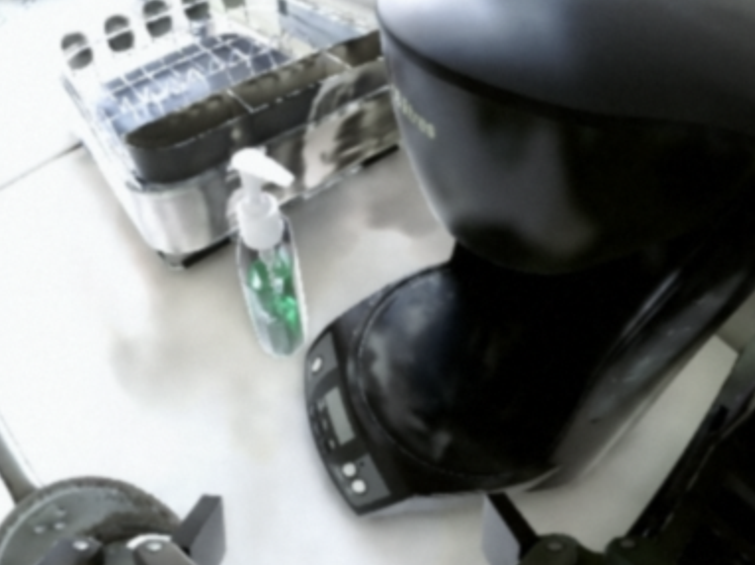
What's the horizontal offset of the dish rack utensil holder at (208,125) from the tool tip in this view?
Roughly 12.3 centimetres to the left.
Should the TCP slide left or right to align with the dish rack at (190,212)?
I'd say left.
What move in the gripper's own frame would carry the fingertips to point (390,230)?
Travel 3.7 centimetres to the right, 13.4 centimetres up and 32.8 centimetres forward.
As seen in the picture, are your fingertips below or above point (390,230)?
In the picture, the fingertips are below point (390,230).
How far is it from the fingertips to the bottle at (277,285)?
19.1 centimetres.
